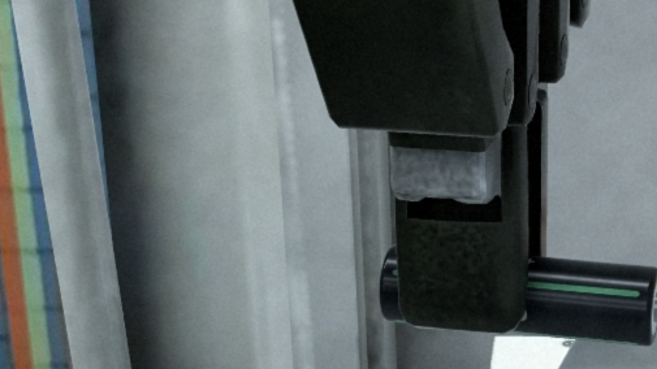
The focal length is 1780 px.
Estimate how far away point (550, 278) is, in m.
0.311
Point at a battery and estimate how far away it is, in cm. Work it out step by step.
Pixel: (639, 308)
Edge pixels: (585, 340), (593, 261)
Size in the image = sqrt((593 - 585)^2 + (340 - 261)^2) = 79 px
True size: about 1.4 cm
Distance = focal length * true size / size in the image = 1780 * 1.4 / 79 = 31.5 cm
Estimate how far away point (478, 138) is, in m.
0.282
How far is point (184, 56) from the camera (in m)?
1.282
